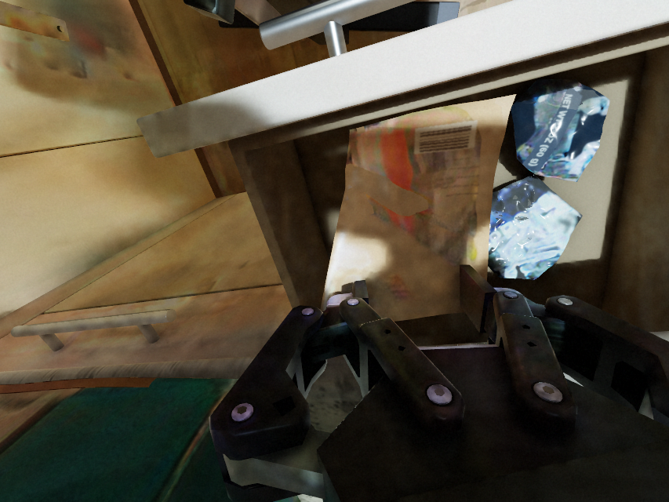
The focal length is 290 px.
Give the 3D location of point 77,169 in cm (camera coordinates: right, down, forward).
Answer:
(-49.7, -15.7, 58.5)

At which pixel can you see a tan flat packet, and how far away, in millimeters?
(397, 167), 141 millimeters

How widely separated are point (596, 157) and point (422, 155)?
14.8 centimetres

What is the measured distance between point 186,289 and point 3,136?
0.423 metres

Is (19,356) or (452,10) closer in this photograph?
(19,356)

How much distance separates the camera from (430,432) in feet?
0.215

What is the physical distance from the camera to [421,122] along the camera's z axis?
0.140 m

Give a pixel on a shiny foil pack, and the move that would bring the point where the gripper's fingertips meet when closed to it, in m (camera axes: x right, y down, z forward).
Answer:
(518,252), offset (0.087, -0.016, 0.031)

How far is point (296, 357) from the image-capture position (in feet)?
0.315

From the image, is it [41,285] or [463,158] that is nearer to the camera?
[463,158]

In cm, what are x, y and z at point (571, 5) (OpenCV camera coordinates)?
(7.6, -7.8, 8.9)

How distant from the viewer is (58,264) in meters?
0.534

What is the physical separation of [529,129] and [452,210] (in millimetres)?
81

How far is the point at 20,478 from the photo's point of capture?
13.3 cm

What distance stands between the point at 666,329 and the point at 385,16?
2.680 ft

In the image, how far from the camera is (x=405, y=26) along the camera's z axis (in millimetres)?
701

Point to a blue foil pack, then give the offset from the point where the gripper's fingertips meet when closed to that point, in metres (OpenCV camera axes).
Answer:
[555, 114], offset (0.085, -0.096, -0.006)

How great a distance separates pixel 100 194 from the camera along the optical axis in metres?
0.620

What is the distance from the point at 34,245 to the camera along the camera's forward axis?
50.7 centimetres

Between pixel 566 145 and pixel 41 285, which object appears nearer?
pixel 566 145
